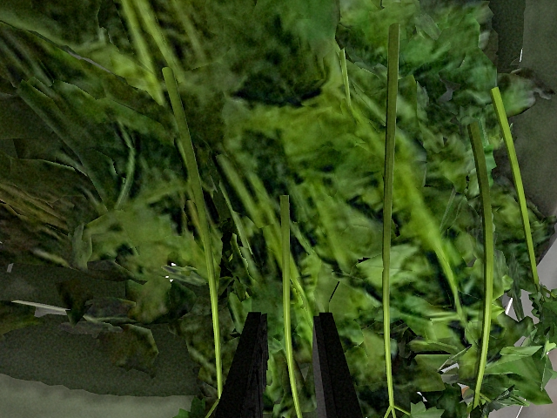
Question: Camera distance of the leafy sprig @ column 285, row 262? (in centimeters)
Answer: I'd say 10 centimeters.

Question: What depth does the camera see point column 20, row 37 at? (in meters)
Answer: Depth: 0.09 meters.

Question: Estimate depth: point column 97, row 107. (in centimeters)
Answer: 10 centimeters, roughly.

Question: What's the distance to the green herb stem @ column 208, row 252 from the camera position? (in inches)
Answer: It's about 4 inches away.

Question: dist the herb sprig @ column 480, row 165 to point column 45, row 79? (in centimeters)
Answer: Approximately 19 centimeters.

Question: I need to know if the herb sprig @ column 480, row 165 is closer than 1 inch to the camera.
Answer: No

